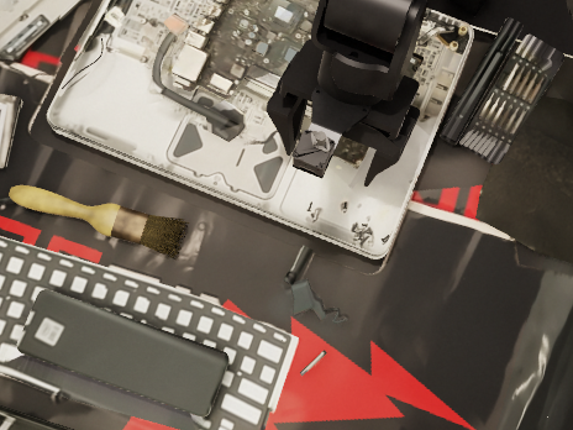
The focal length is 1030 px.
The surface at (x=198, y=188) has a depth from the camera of 932 mm.
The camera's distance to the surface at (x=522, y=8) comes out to 1502 mm.
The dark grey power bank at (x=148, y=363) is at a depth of 892 mm.
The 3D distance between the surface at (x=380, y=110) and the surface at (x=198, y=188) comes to 198 mm.
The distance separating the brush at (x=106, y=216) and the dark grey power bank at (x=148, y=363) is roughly 138 mm.
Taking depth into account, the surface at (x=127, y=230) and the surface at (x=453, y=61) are 334 mm apart.
